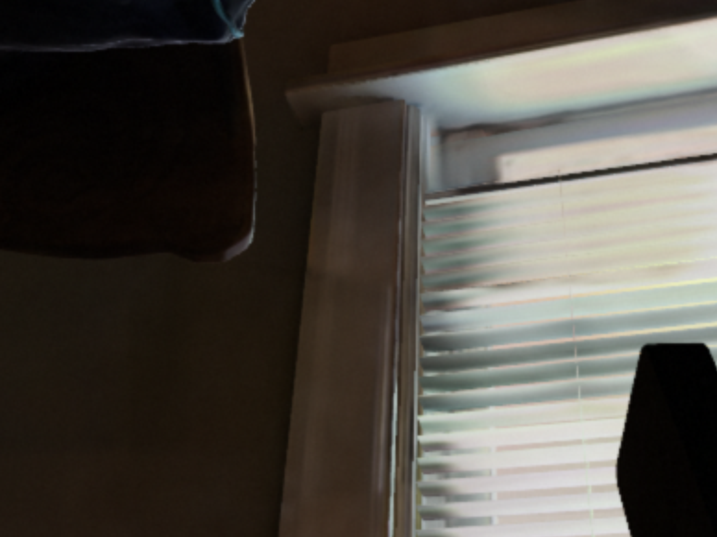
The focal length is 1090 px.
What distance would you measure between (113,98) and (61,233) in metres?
0.092

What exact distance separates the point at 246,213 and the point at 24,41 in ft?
0.494

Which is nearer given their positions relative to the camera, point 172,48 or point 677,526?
point 677,526

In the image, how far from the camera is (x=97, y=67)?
0.665m

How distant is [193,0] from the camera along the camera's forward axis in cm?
51.4

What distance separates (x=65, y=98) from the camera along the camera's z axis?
2.167ft

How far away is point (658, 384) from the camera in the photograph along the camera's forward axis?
0.113m

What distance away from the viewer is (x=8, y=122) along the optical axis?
25.91 inches

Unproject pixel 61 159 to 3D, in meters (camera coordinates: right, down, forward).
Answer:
(-0.178, -0.065, 0.646)

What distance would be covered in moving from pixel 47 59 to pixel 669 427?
61.5 cm

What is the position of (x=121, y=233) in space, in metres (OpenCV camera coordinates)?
(-0.136, -0.020, 0.618)

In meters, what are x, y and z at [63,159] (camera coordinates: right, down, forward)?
(-0.176, -0.065, 0.646)

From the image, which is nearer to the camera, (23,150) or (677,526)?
(677,526)

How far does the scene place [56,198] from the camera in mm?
635

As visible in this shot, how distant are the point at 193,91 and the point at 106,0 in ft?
0.503

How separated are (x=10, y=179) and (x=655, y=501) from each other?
58.4 cm

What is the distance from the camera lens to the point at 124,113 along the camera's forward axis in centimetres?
65.2

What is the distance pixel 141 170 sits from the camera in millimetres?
635

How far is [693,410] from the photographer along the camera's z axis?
10.9 centimetres
